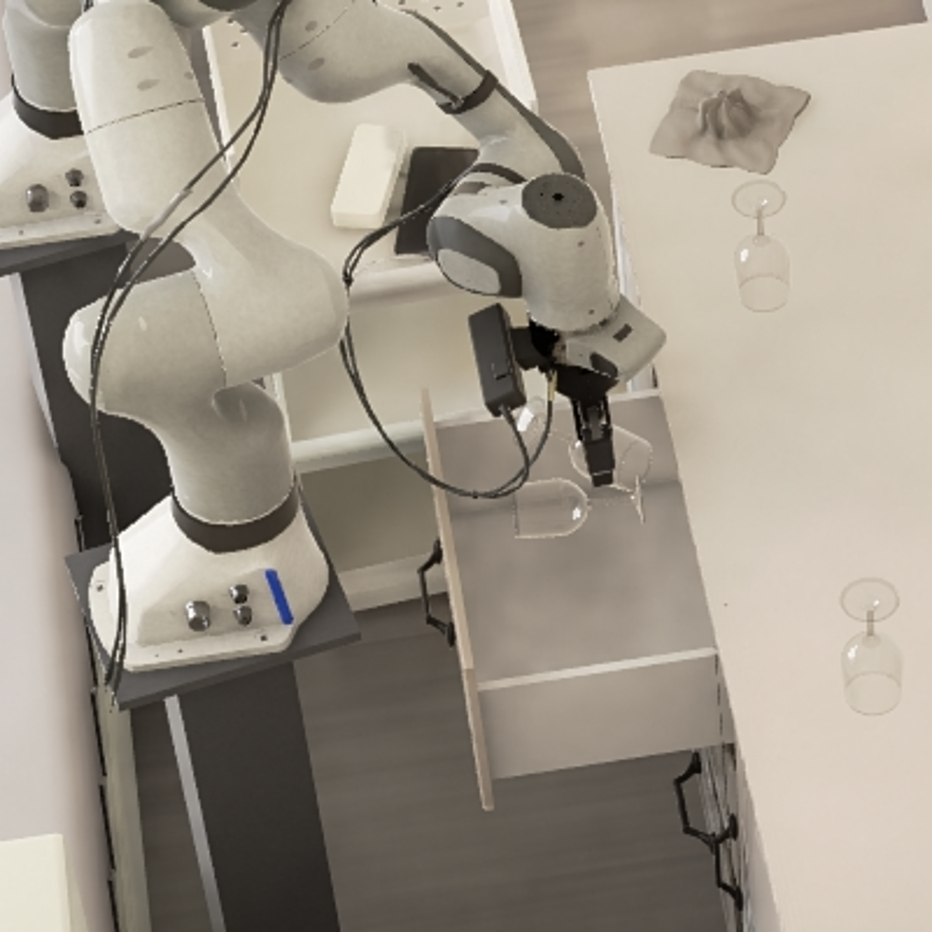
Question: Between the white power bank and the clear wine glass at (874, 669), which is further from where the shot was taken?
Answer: white power bank

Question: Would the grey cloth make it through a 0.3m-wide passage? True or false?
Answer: true

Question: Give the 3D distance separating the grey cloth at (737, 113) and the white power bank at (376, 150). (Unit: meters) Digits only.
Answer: 0.53

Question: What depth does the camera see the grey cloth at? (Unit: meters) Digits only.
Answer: 4.73

